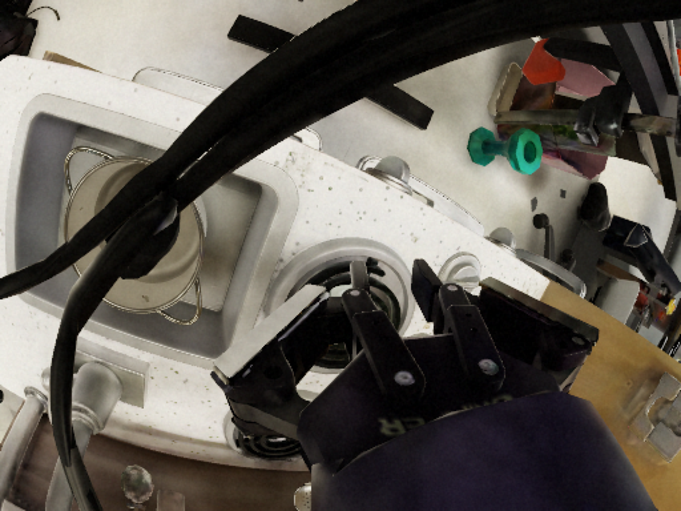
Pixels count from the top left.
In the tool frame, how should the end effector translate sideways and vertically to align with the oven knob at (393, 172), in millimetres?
The in-plane displacement from the gripper axis to the oven knob at (393, 172) amounts to 24 mm to the right and 47 mm up.
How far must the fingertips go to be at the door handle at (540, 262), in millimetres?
Looks like 371 mm.
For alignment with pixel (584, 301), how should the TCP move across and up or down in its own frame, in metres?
The sideways and vertical offset from the gripper's axis to pixel (584, 301) is 0.284 m to the right and 0.085 m down.
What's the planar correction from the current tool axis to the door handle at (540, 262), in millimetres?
In the gripper frame, pointing the fingers straight at the door handle at (540, 262) calls for a shift of 299 mm to the right and 85 mm down.
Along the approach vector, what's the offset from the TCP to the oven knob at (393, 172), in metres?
0.122 m in the pointing direction.
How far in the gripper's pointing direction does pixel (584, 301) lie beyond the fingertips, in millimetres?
About 76 mm along the axis.
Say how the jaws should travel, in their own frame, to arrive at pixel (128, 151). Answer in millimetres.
The fingertips will meet pixel (128, 151) after a gripper-frame move of 222 mm to the left, 85 mm up and 78 mm forward.
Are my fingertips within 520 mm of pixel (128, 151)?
Yes.
